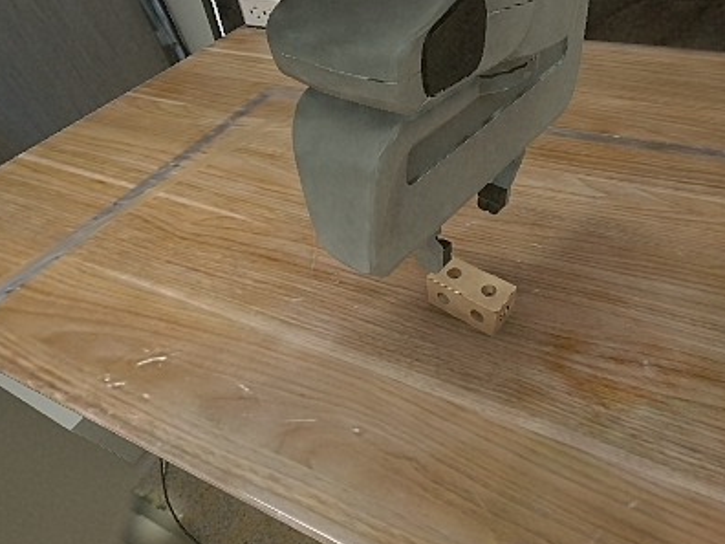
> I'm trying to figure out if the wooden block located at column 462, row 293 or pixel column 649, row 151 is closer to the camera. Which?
wooden block located at column 462, row 293
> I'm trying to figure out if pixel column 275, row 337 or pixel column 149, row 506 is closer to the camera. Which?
pixel column 275, row 337
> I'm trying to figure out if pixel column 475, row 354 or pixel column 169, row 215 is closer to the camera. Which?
pixel column 475, row 354
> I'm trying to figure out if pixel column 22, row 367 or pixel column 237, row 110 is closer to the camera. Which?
pixel column 22, row 367
